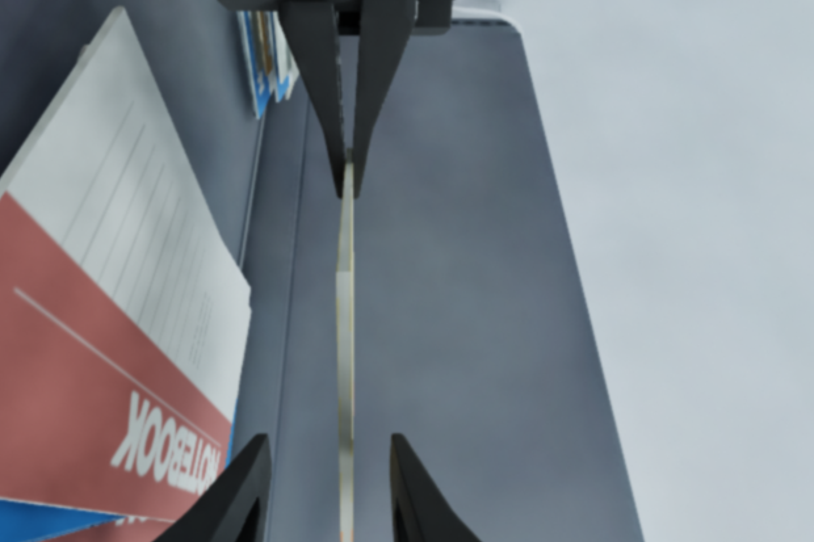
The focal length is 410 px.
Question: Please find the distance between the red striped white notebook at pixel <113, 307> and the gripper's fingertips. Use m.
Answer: Around 0.106 meters, I'd say.

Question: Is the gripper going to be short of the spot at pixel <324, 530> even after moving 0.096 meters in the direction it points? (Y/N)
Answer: Y

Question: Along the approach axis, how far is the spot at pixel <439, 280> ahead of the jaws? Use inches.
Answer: The spot at pixel <439, 280>: 12.0 inches.

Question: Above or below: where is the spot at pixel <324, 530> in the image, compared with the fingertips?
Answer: The spot at pixel <324, 530> appears below the fingertips in the image.

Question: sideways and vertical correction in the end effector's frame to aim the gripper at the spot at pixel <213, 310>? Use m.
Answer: Move 0.087 meters left and 0.047 meters down.

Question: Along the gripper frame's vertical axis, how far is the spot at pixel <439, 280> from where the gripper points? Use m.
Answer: You'd move 0.095 meters down.

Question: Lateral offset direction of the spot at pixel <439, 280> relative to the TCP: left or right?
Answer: right

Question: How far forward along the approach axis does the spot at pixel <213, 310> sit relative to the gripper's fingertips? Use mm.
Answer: 157 millimeters from the fingertips.

